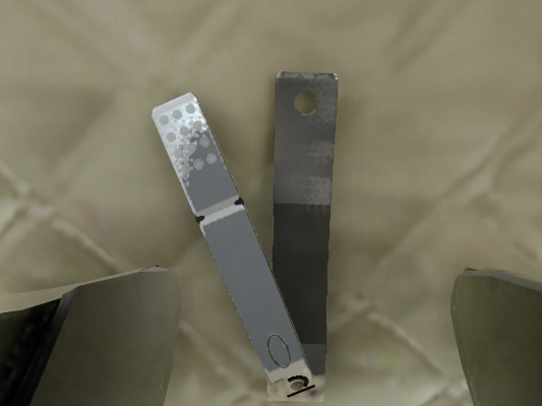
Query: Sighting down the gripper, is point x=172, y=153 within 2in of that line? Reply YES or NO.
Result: YES
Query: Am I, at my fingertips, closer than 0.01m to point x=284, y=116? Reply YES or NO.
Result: NO
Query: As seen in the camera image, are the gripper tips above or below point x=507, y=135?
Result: below
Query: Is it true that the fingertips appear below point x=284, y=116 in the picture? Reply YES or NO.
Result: YES
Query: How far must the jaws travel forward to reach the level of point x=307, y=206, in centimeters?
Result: 1.4cm
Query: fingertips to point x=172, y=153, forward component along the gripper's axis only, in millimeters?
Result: 17mm
